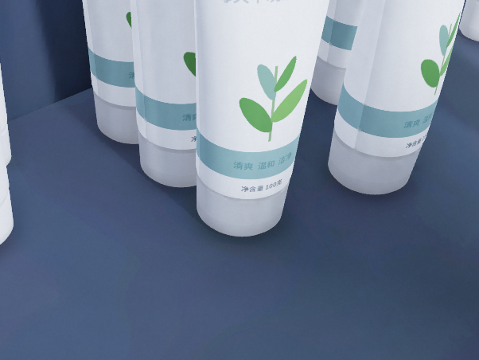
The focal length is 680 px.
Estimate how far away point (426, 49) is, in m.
0.25
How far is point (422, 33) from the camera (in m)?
0.24
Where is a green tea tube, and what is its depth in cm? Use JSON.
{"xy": [406, 21], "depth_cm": 23.8}
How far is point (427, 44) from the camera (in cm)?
24.5
